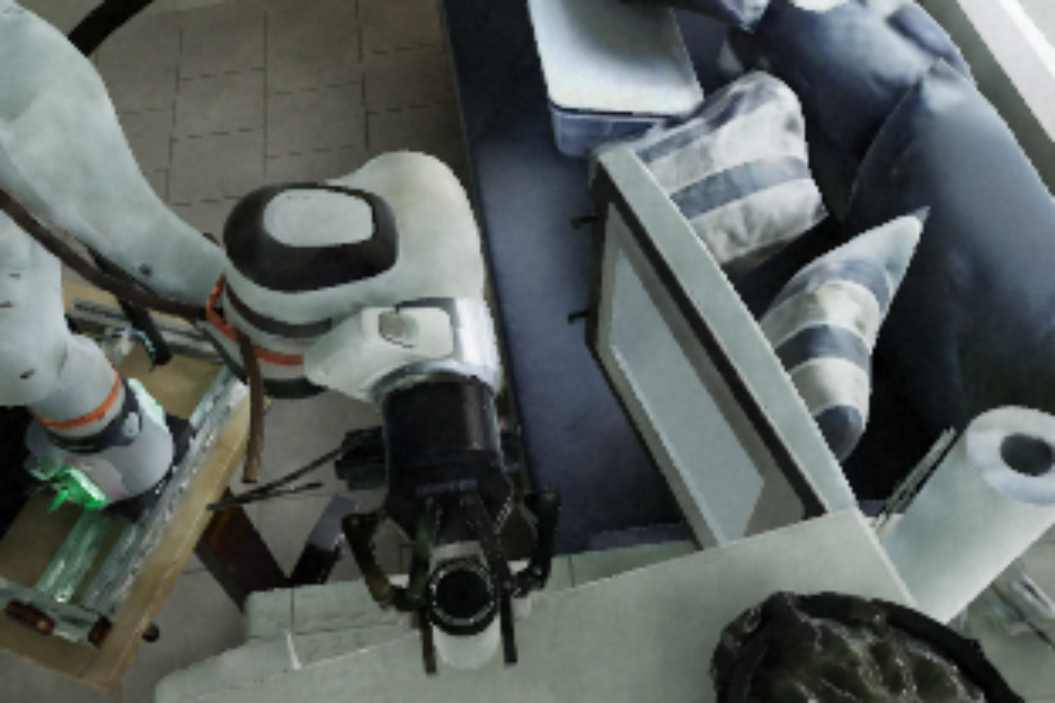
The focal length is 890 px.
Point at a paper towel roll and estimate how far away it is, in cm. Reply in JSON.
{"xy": [951, 532], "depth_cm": 73.9}
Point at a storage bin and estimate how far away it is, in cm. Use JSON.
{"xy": [586, 72], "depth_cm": 189.8}
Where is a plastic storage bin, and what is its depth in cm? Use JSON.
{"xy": [583, 136], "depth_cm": 194.3}
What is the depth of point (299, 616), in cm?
97.5
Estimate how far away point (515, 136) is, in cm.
207.6
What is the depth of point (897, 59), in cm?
161.1
